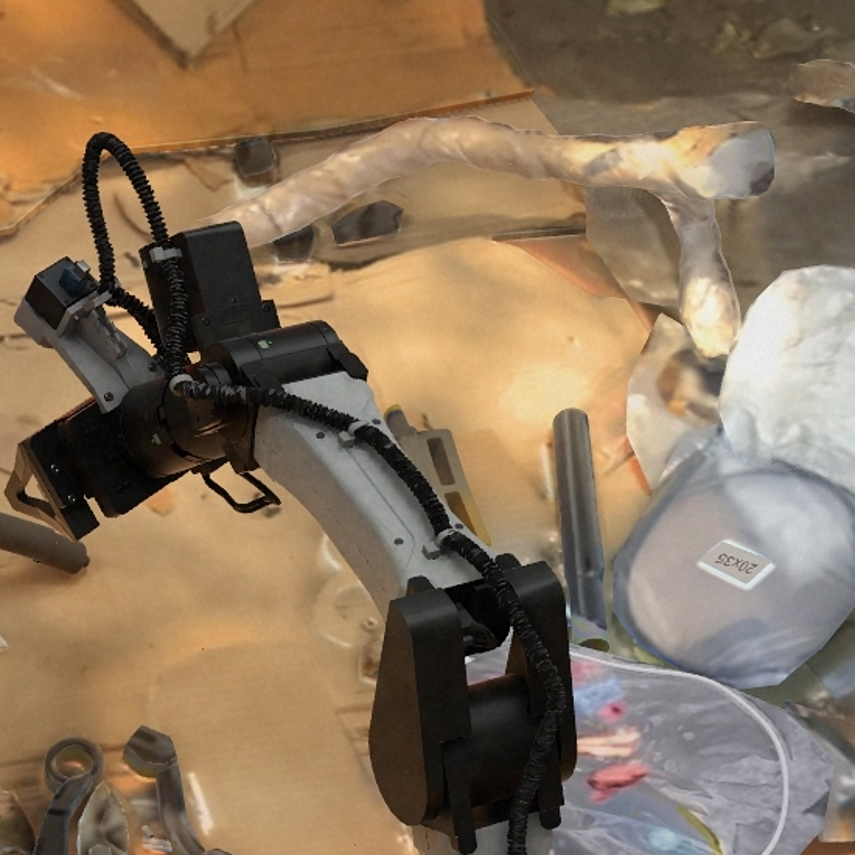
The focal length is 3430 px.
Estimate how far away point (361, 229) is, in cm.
255.0
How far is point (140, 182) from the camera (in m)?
1.944
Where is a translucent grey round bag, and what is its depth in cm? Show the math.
Location: (748, 611)
Edges: (639, 516), (845, 619)
Size in pixels = √((845 - 639)² + (619 - 516)²) = 230 px
Actual size ≈ 16.6 cm
Depth = focal length · actual size / size in pixels = 3430 · 16.6 / 230 = 247.6 cm
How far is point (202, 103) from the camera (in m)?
2.619
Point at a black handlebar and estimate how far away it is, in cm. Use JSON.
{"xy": [41, 544], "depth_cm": 222.8}
